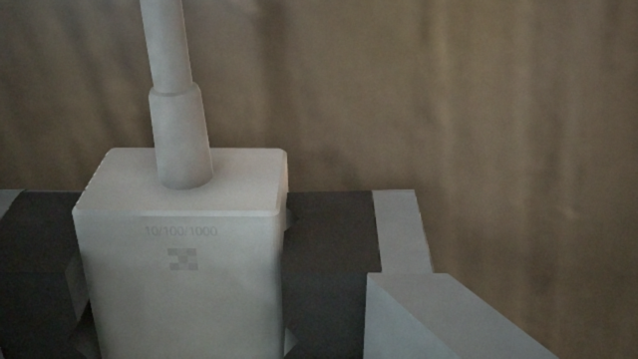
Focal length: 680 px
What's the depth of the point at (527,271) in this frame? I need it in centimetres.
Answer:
11.5
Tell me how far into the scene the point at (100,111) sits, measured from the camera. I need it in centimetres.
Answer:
9.7
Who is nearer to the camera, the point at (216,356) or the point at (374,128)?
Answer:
point at (216,356)
